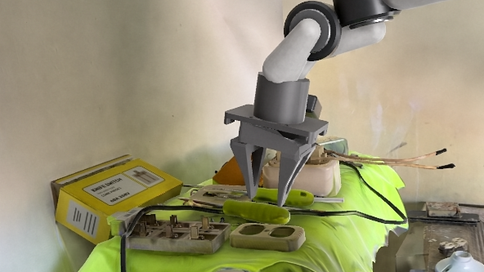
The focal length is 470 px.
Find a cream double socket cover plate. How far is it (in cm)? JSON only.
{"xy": [274, 242], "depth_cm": 52.8}
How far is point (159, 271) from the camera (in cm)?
53.0
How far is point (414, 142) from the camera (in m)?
1.377
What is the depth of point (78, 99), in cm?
69.6
